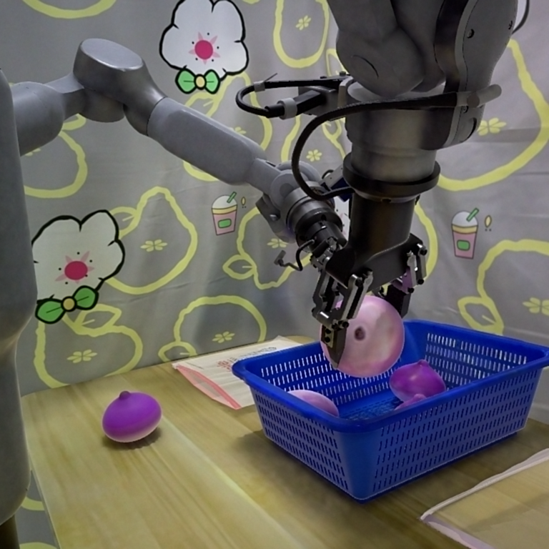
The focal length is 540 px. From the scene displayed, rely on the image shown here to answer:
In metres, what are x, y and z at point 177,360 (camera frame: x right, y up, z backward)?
(-0.195, -0.173, -1.092)

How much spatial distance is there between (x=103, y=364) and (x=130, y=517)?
0.490 metres

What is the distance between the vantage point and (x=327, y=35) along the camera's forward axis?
3.149 feet

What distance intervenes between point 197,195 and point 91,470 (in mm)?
563

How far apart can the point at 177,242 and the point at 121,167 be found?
0.579ft

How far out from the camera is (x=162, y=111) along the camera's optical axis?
831mm

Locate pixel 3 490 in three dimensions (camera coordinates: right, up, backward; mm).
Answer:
(-216, -172, -434)

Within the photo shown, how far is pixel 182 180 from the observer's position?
1.054 metres

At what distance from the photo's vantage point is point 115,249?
1003 millimetres

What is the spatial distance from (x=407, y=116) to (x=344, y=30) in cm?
6.7

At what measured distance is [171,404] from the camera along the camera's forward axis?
86.7cm

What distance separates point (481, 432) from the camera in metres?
0.634

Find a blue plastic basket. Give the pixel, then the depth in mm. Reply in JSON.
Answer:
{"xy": [502, 399], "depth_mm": 634}

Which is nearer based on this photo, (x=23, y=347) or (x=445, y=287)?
(x=445, y=287)

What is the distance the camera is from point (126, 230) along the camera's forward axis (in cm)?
101.1

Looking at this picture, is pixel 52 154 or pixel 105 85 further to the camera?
pixel 52 154

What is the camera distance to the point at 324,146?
1.038 metres

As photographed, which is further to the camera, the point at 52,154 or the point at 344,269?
the point at 52,154
